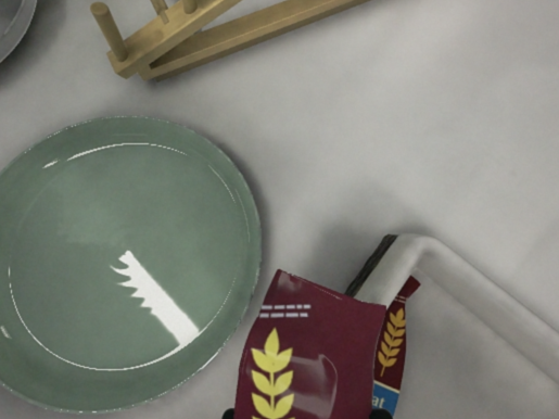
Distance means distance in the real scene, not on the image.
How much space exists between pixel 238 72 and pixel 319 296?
197 millimetres

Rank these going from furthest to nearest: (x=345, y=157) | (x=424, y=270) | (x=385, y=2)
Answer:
1. (x=385, y=2)
2. (x=345, y=157)
3. (x=424, y=270)

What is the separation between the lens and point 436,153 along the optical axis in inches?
8.48

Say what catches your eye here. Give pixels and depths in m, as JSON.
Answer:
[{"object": "light green plate", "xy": [66, 266], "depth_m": 0.191}, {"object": "wooden plate rack", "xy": [159, 53], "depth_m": 0.185}]

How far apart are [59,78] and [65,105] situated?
2.4 cm

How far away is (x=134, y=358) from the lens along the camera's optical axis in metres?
0.184

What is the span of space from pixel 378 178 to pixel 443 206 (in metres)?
0.056

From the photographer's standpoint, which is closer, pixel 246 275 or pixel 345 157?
pixel 246 275

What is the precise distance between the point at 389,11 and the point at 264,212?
21.6 centimetres

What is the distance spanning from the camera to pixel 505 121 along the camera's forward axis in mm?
221

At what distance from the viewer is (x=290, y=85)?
220 mm

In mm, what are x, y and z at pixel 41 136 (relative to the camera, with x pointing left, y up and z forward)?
(175, 55, 208)

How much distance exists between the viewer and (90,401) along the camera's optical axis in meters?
0.170

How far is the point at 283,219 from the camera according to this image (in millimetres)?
204

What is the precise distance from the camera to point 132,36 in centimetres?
18.3

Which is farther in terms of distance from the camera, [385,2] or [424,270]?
[385,2]

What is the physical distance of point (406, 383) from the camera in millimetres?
185

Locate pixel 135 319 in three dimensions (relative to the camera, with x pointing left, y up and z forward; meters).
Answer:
(0.093, -0.071, 0.187)
